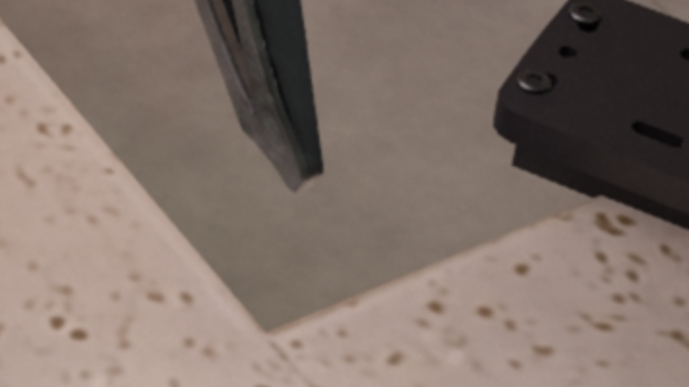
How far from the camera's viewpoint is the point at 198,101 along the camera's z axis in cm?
187.2

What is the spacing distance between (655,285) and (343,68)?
135.3cm

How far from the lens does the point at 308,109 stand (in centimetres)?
30.0

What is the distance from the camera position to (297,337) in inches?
21.86

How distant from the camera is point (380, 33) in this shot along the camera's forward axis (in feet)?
6.481

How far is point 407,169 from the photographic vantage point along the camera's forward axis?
183.7 cm

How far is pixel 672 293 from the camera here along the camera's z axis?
1.918 ft

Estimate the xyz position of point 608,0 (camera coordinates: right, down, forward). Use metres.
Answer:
(0.078, -0.057, 0.652)

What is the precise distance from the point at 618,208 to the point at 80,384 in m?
0.163

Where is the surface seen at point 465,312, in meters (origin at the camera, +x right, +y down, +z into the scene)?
(0.031, 0.031, 0.570)

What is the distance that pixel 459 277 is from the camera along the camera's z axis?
579 mm

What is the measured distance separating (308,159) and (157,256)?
275mm

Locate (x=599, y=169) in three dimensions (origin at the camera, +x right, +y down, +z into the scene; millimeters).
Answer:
(69, -7, 603)

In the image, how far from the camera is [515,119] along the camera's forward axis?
0.607 m

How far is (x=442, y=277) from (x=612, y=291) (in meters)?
0.045

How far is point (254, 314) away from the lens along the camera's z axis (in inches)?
66.33
